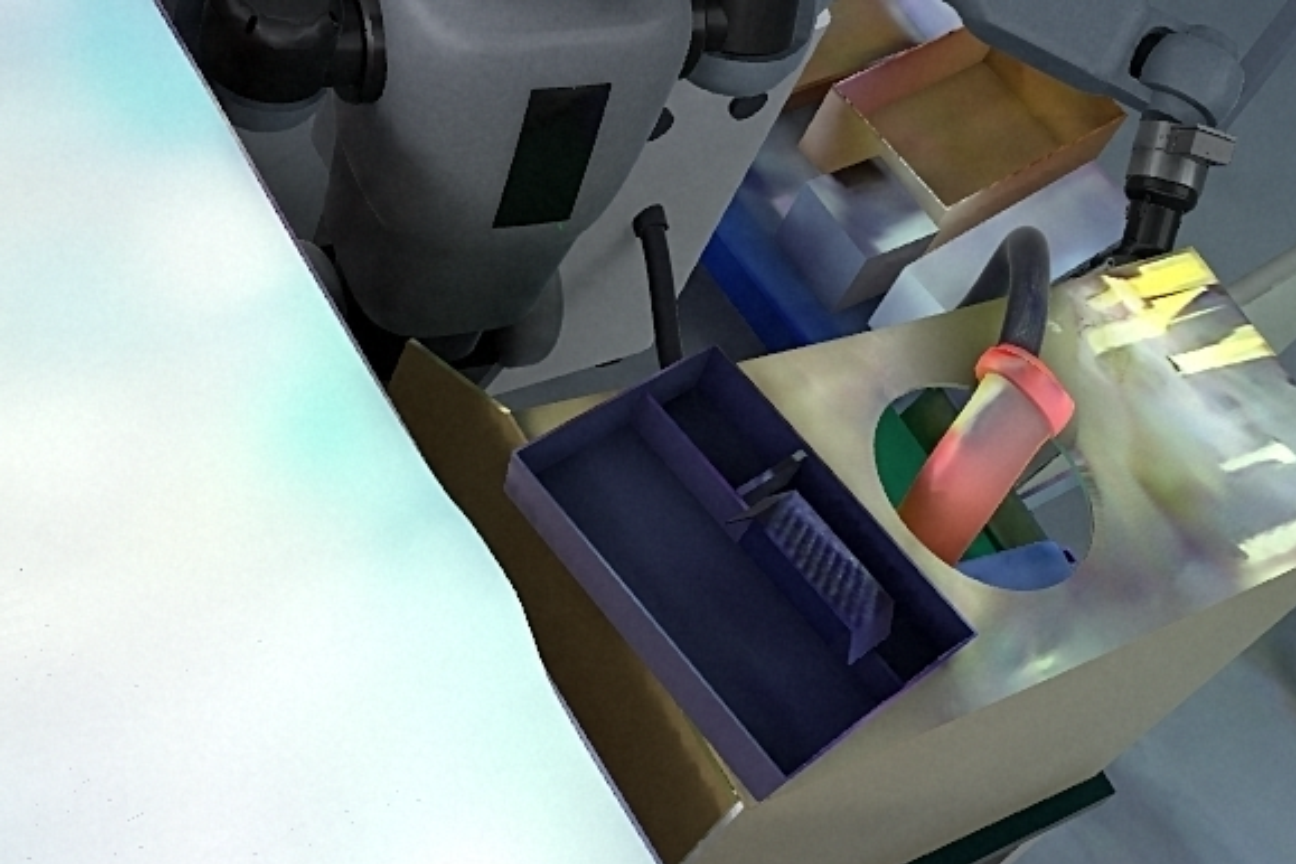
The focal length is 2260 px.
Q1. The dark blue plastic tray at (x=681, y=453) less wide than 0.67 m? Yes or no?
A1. yes

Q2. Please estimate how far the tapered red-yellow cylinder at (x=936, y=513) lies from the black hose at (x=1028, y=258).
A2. ~0.22 m

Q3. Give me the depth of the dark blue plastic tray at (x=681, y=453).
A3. ~1.50 m

